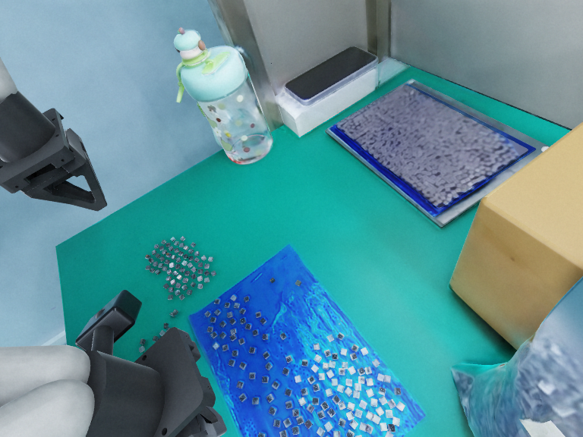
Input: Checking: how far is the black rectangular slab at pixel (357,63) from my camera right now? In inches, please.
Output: That's 20.8 in.
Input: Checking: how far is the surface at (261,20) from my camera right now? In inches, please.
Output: That's 18.5 in.
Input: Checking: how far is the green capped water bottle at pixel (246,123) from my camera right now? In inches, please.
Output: That's 18.4 in.
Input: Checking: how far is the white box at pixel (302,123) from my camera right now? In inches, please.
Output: That's 20.5 in.
